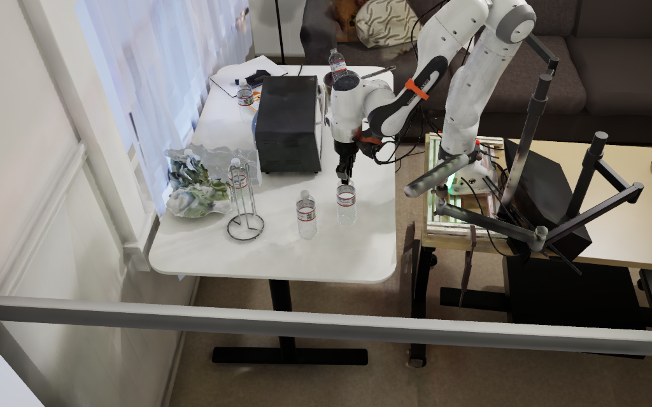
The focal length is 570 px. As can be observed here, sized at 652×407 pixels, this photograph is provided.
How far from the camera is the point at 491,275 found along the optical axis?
8.776 feet

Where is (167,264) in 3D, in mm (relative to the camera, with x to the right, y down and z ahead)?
(-504, 194, 1819)

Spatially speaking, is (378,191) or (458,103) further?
(378,191)

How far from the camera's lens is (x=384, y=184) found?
2049 mm

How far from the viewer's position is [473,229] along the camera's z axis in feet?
5.837

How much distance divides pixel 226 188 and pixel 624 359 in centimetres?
177.1

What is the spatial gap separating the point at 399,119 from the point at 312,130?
53.1cm

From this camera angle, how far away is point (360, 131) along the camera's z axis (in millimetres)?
1596

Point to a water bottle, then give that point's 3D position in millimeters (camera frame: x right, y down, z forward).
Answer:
(306, 210), at (-60, 23, 1764)

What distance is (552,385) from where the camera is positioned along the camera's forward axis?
2290 millimetres

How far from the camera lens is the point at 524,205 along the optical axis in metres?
1.821

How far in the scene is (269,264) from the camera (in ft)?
5.930

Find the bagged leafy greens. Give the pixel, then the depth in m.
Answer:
(198, 185), 1.941 m

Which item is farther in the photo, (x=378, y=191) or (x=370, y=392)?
(x=370, y=392)

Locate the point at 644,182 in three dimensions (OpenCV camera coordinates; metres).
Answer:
(1.120, -0.075, 2.010)

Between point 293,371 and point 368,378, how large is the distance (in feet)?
1.010

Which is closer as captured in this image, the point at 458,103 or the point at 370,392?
the point at 458,103

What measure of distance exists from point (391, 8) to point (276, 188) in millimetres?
1687

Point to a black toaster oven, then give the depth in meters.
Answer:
[277,131], 1.949 meters

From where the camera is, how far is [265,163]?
80.38 inches
